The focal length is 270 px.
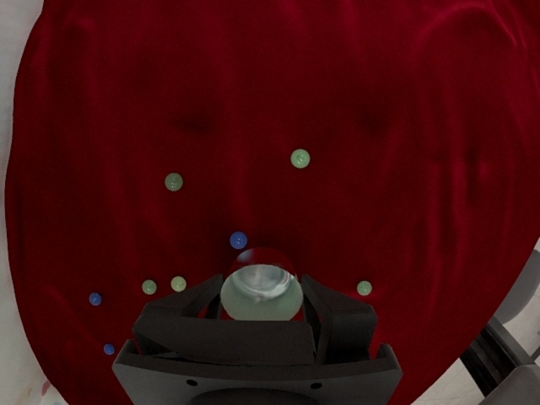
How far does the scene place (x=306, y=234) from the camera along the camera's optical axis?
0.215 meters

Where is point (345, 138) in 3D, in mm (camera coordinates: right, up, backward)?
(56, 47, -191)

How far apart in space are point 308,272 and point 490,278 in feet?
0.779

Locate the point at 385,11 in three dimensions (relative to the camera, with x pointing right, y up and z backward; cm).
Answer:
(8.9, 14.8, -15.8)

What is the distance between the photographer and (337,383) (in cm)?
7.1

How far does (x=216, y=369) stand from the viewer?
0.242 feet

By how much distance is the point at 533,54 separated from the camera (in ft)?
0.513

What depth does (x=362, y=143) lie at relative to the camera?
0.631ft

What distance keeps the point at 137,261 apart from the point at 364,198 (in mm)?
205

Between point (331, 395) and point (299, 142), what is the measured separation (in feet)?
0.526

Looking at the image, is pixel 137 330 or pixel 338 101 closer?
pixel 137 330

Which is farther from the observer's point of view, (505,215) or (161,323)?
(505,215)

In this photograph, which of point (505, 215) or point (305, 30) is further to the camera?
point (505, 215)

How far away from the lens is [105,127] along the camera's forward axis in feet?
0.601

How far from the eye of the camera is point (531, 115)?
17.8 centimetres

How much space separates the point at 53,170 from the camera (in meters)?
0.191

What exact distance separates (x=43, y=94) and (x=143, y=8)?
118 millimetres

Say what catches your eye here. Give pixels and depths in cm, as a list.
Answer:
- small tin [246,286]: 19.5 cm
